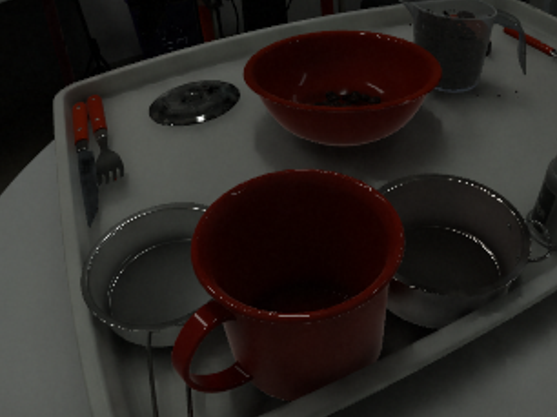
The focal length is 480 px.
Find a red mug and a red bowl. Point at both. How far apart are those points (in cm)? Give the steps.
Red mug: pixel (279, 250), depth ≈ 26.2 cm
Red bowl: pixel (408, 75), depth ≈ 41.2 cm
Difference across the image ≈ 18.9 cm
Depth difference = 41.2 − 26.2 = 15.0 cm
Straight-line distance = √(difference across the image² + depth difference²) = √(18.9² + 15.0²) = 24.1 cm
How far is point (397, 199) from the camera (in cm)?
29.7
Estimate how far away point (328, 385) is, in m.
0.214
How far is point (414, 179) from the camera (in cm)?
29.4
